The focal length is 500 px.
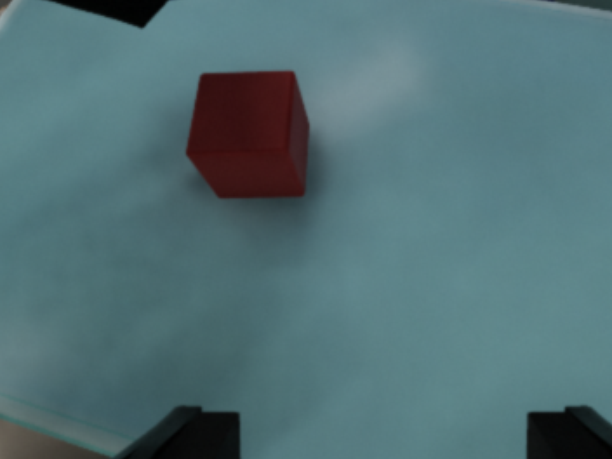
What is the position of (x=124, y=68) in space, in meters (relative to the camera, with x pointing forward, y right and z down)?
(0.231, -0.079, -0.071)

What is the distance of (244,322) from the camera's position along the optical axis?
181 millimetres

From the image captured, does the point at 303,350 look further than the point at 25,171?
No

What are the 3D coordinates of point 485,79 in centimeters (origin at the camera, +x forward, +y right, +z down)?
(20.0, 7.5, -6.3)

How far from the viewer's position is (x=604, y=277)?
0.165 meters

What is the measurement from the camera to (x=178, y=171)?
0.681 ft

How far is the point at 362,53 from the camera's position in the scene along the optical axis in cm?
21.5

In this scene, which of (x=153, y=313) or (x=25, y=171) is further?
(x=25, y=171)

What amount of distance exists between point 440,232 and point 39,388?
0.484 ft

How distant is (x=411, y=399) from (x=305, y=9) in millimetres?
172

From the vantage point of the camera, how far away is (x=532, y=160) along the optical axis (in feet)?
0.604

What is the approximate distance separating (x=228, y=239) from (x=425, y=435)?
97 millimetres

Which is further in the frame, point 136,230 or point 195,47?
point 195,47

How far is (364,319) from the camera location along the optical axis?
0.174 metres

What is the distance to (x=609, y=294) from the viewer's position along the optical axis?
0.163 m

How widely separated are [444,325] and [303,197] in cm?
7.1

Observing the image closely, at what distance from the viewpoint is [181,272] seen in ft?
0.630
